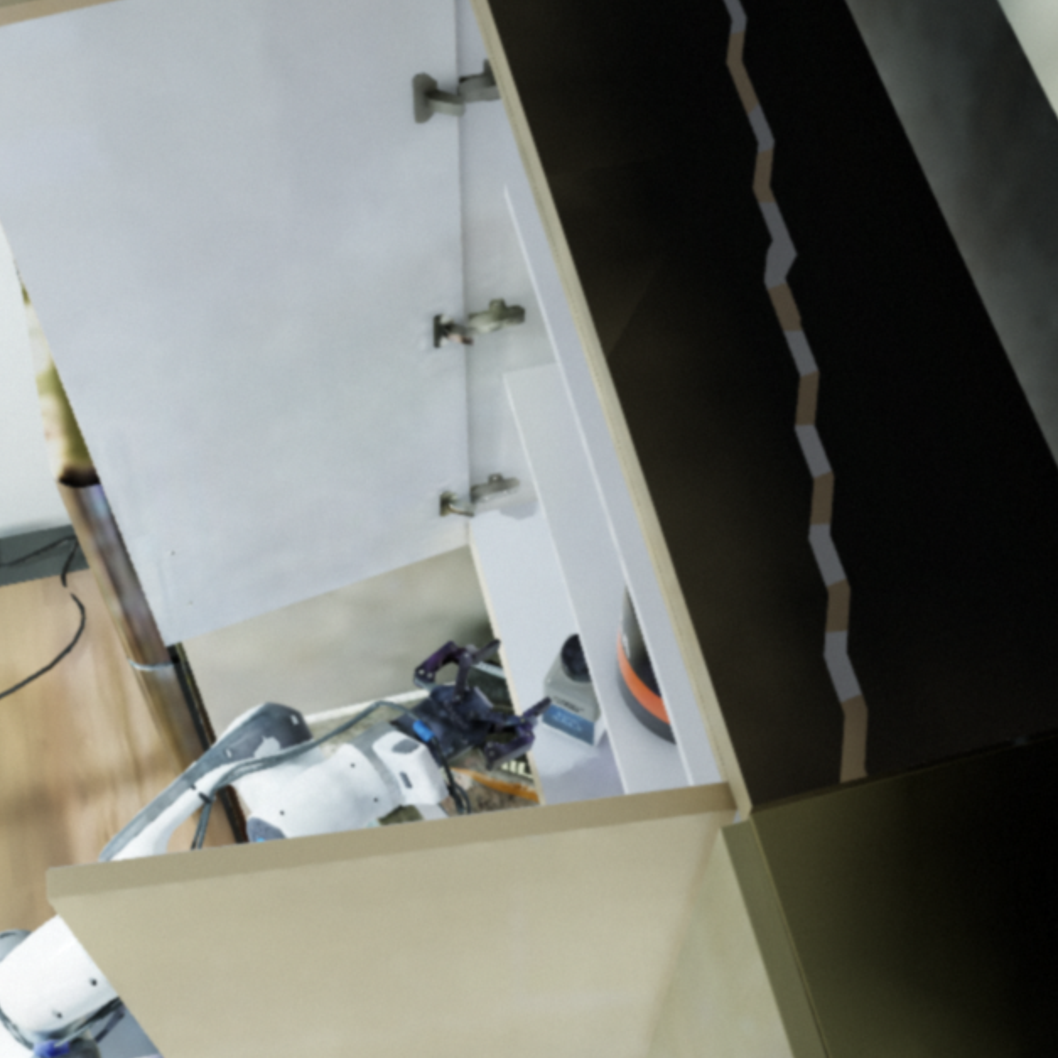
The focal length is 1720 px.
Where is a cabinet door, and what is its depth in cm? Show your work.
Position in the image: (225, 221)
Edges: (43, 335), (462, 243)
Size in pixels = sqrt((462 - 43)^2 + (335 - 243)^2) = 429 px
Actual size: about 40.9 cm
Distance = focal length * actual size / size in pixels = 1720 * 40.9 / 429 = 164.0 cm
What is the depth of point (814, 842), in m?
1.028
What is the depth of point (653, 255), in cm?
121.3
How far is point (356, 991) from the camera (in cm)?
126.3
